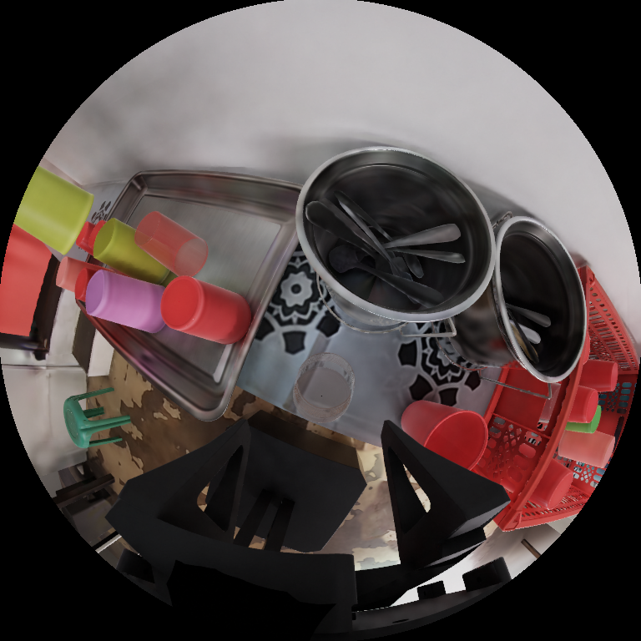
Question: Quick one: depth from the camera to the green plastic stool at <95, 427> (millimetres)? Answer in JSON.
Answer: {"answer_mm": 741}

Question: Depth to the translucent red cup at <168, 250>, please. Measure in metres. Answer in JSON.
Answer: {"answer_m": 0.229}

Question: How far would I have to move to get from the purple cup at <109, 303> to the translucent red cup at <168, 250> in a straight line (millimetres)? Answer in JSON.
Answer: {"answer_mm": 103}

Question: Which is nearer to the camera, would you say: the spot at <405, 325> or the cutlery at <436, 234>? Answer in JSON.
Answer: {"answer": "cutlery at <436, 234>"}

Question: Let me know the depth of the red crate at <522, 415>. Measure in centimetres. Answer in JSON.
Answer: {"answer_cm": 17.8}

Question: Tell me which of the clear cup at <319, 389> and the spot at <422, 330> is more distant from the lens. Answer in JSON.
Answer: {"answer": "spot at <422, 330>"}

